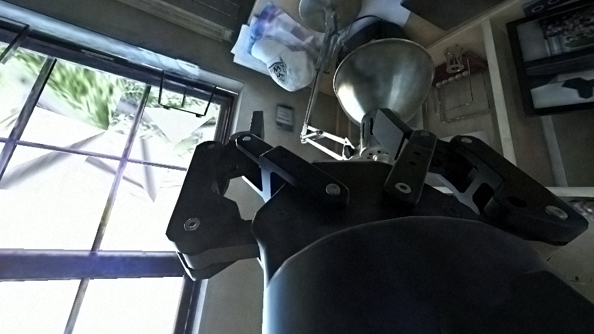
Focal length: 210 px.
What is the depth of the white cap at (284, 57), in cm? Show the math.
True span: about 23.1 cm
Endpoints: (266, 37), (308, 84)
Apparent span = sqrt((308 - 266)^2 + (84 - 37)^2) = 63 px
Distance = focal length * true span / apparent span = 210 * 23.1 / 63 = 77.0 cm
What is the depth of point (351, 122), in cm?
105.0
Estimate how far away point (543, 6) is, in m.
0.515
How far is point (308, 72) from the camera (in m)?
0.782
